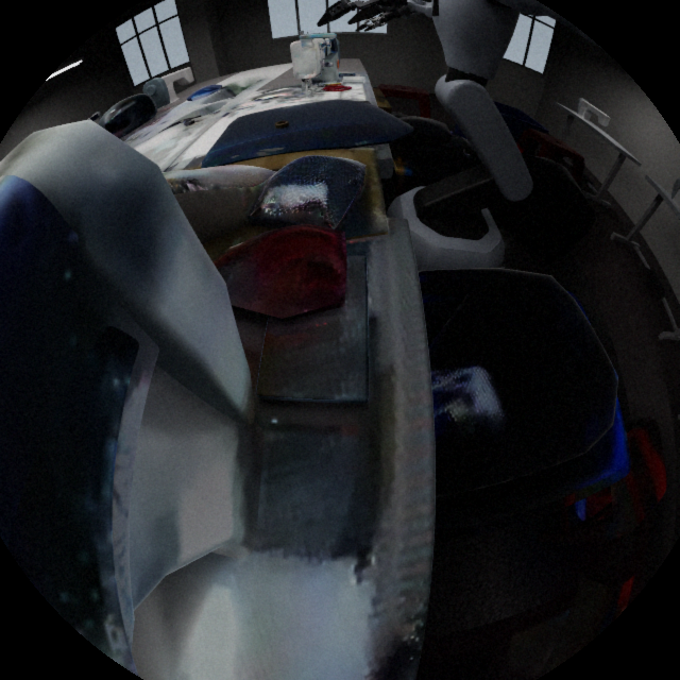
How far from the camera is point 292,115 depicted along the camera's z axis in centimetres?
50.5

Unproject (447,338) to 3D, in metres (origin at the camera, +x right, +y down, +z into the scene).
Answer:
(0.184, -0.003, 0.438)

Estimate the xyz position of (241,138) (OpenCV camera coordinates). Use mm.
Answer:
(-215, -440, 449)

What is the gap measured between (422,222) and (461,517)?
969mm

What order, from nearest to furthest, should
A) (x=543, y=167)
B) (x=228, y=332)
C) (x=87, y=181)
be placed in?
(x=87, y=181), (x=228, y=332), (x=543, y=167)

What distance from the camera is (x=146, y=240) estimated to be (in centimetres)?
6.6

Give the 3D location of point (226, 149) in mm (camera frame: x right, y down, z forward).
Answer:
(-233, -393, 427)

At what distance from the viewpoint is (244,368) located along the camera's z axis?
0.163 meters

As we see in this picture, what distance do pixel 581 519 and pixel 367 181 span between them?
145.5 centimetres

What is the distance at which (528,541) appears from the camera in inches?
25.74

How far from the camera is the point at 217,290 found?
4.44 inches

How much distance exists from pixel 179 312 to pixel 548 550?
1353mm

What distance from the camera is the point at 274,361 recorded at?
0.220 m

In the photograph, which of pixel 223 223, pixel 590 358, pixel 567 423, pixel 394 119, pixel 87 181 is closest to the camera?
pixel 87 181

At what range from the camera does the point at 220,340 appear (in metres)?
0.120

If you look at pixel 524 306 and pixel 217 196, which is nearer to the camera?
pixel 217 196

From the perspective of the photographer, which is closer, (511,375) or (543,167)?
(511,375)

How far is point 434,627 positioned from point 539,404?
37.73 inches

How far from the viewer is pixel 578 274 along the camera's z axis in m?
1.207

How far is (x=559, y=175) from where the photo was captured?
868mm

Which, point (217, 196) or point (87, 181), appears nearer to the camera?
point (87, 181)

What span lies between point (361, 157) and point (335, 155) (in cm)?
4.6

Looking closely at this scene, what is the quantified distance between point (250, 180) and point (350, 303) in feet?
0.673
